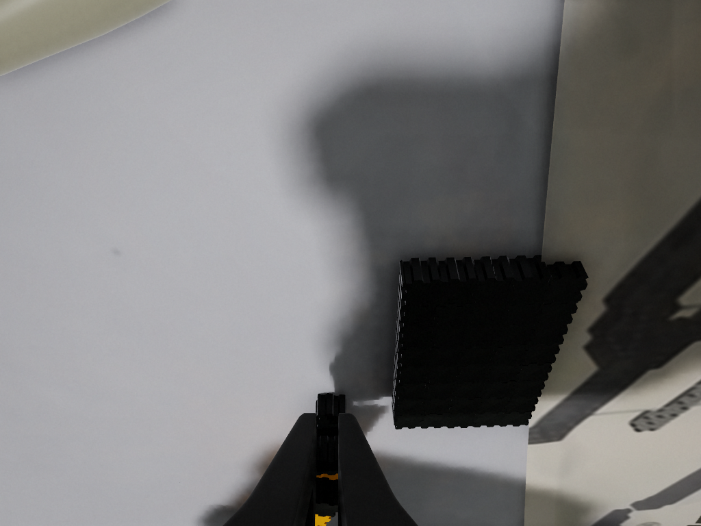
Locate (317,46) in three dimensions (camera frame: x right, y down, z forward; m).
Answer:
(-0.004, -0.028, 0.067)

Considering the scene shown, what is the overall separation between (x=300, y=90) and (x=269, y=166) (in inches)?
0.52

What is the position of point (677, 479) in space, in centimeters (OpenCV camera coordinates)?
(9.8, 6.5, 15.5)

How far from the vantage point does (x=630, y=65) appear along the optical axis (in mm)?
67

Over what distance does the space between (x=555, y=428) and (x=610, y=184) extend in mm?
77

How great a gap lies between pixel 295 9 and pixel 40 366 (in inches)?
3.82

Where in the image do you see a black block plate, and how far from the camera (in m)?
(495, 367), 0.107 m

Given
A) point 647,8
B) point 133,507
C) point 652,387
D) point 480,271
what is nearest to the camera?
point 647,8

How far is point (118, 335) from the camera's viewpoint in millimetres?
108

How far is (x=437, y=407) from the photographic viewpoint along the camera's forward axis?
0.118m

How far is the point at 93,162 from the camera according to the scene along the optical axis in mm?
79

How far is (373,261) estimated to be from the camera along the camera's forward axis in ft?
0.307

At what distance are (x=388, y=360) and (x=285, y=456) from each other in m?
0.035

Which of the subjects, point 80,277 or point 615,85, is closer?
point 615,85

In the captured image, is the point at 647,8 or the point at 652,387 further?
the point at 652,387

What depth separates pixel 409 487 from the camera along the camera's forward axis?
0.161 m

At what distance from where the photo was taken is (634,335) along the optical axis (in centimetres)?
10.6

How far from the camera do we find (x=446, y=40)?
6.6 cm
